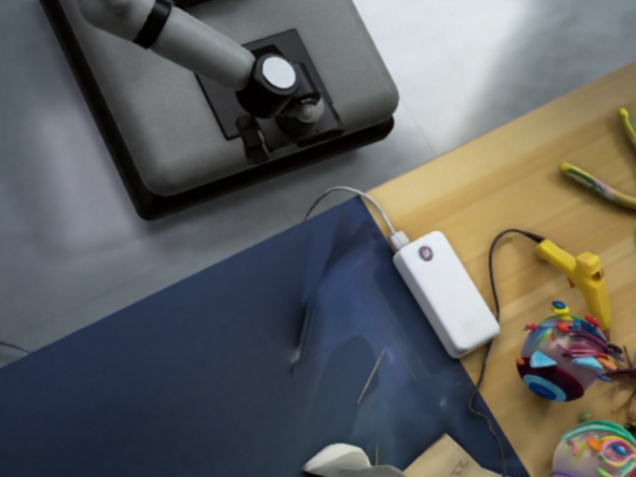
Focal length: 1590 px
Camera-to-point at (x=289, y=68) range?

roughly 1.94 m

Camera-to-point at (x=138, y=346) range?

roughly 1.84 m

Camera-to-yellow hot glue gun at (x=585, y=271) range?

roughly 1.94 m

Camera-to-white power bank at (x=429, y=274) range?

roughly 1.94 m

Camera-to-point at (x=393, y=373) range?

roughly 1.92 m

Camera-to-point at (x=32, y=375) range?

roughly 1.80 m

